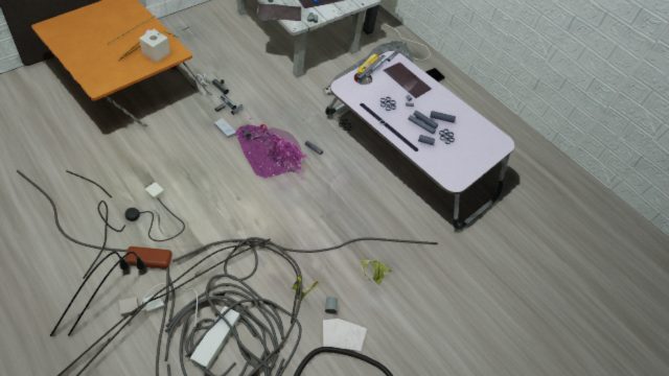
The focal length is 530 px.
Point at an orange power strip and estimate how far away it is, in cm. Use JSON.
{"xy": [144, 259], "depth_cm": 192.9}
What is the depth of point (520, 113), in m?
2.627
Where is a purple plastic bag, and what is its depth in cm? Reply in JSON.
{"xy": [273, 158], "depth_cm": 225.3}
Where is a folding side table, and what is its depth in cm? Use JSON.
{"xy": [474, 137], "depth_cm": 214.3}
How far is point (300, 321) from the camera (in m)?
1.896
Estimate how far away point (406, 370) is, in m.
1.835
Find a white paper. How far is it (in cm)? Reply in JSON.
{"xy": [338, 329], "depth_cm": 188.0}
